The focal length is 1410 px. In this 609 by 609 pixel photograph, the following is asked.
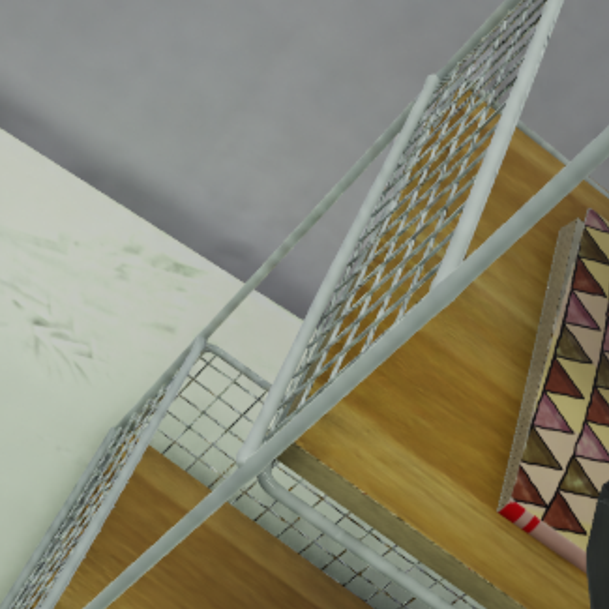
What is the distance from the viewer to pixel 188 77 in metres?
0.68

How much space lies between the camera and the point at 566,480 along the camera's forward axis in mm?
377

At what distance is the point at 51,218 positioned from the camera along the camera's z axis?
27.24 inches

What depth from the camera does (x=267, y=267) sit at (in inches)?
21.63

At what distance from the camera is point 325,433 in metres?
0.35

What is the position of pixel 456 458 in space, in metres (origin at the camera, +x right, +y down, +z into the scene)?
(0.040, 0.040, 0.367)

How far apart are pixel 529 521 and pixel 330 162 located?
1.164ft

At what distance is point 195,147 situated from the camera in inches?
27.65

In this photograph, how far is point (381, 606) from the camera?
0.67 meters

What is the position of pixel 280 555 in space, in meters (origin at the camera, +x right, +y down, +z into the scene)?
(-0.011, 0.114, 0.633)

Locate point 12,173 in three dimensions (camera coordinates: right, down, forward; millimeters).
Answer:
(-144, -65, 694)

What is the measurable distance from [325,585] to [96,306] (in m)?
0.17

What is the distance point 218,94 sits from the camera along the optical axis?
0.68 metres

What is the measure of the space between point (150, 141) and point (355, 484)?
15.57 inches

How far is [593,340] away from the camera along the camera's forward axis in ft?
1.37
